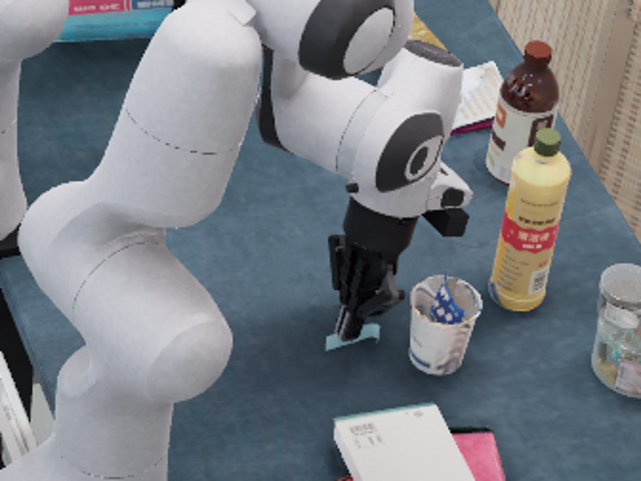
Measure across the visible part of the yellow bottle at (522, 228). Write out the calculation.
Actual size ~ 6.1 cm
Opposite edges: (501, 224), (556, 236)
Apparent size = sqrt((556 - 501)**2 + (236 - 224)**2) = 56 px
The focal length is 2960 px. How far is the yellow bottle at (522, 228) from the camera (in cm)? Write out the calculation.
Distance = focal length * actual size / apparent size = 2960 * 6.1 / 56 = 322.4 cm
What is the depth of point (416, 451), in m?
3.034
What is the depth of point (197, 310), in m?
2.639
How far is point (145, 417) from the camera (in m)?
2.746
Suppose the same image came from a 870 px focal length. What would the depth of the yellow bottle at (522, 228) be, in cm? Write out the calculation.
Distance = focal length * actual size / apparent size = 870 * 6.1 / 56 = 94.8 cm
